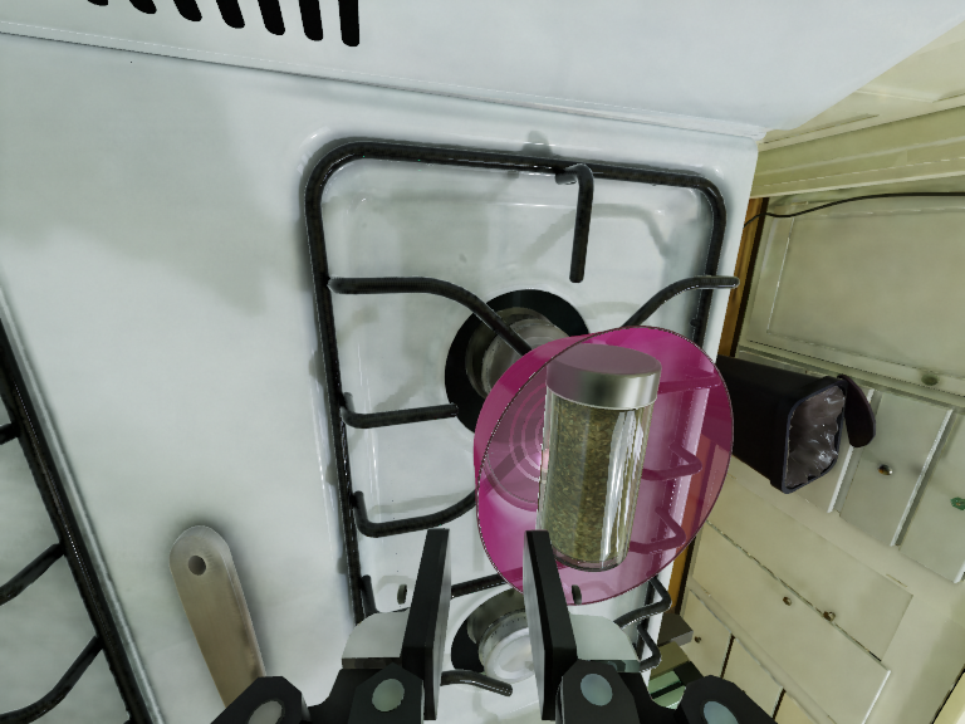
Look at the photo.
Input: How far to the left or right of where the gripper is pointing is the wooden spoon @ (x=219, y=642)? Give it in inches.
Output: About 5.3 in left, I think.
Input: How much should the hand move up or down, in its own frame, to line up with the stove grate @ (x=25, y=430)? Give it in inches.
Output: The gripper's vertical error to the stove grate @ (x=25, y=430), expressed in its own frame, is 0.9 in up.
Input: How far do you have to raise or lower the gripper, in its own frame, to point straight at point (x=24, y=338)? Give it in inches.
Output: The gripper's vertical error to point (x=24, y=338), expressed in its own frame, is 2.3 in up.
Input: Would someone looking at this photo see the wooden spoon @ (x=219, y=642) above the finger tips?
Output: No.
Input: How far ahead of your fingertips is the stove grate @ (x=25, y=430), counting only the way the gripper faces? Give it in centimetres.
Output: Approx. 3.8 cm.
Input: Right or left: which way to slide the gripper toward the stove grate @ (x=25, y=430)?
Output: Confirmed: left.
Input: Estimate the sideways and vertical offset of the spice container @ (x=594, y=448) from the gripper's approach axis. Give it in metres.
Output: The in-plane displacement from the gripper axis to the spice container @ (x=594, y=448) amounts to 0.041 m right and 0.018 m up.
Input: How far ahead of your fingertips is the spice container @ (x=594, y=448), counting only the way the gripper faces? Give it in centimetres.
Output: Around 3.2 cm to go.
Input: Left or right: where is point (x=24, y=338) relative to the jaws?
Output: Left, that's it.
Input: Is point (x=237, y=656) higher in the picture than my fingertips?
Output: No.
